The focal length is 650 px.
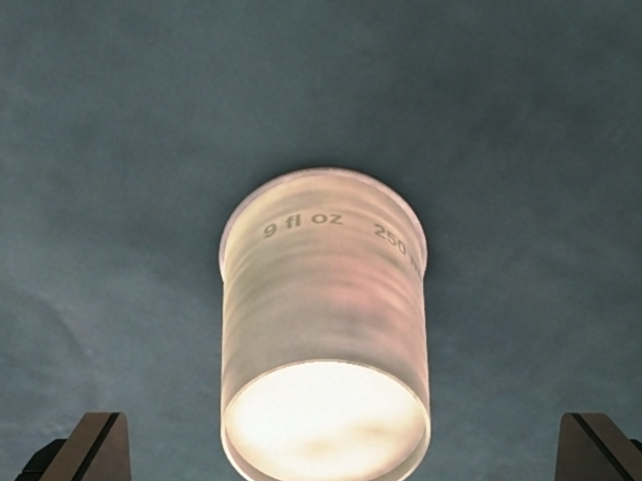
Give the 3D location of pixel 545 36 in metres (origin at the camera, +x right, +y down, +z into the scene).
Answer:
(0.066, -0.060, 0.193)

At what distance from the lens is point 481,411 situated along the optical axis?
274 millimetres

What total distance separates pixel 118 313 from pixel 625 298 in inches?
7.52

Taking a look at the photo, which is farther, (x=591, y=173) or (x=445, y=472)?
(x=445, y=472)

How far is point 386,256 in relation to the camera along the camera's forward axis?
0.19 m

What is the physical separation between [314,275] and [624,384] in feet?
0.54

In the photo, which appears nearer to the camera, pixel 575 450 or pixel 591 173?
pixel 575 450

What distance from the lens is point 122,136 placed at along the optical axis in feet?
0.68

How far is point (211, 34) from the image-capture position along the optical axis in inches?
7.53

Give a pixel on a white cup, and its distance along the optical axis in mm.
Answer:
(326, 285), 171 mm

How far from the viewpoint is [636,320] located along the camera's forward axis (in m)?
0.25

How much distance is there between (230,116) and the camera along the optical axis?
20.5 centimetres

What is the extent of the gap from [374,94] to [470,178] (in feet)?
0.15

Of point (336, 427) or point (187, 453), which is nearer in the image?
point (336, 427)

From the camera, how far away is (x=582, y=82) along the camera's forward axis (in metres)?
0.20

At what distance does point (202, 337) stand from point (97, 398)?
0.189ft

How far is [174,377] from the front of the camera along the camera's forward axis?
0.864 feet

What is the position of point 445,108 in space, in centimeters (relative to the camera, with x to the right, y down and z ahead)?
(3.9, -4.2, 20.4)
